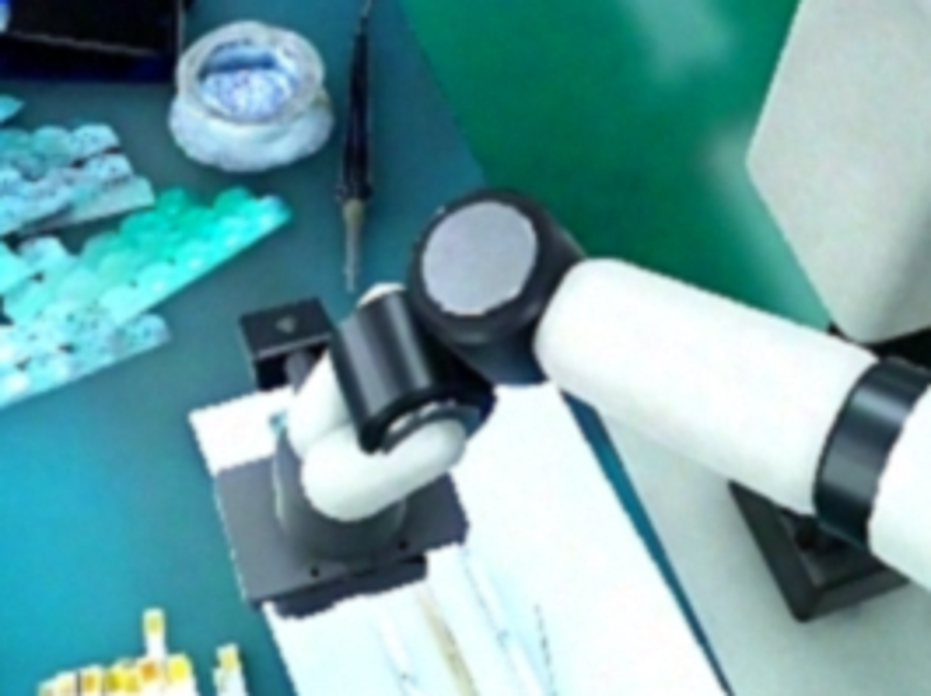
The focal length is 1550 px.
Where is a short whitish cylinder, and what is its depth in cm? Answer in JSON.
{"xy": [201, 138], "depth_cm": 99.6}
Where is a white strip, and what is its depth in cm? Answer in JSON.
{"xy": [222, 652], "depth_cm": 79.2}
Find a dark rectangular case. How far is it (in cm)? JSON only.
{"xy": [127, 1], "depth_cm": 101.9}
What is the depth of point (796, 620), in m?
1.451
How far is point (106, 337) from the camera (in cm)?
89.5
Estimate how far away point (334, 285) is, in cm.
94.6
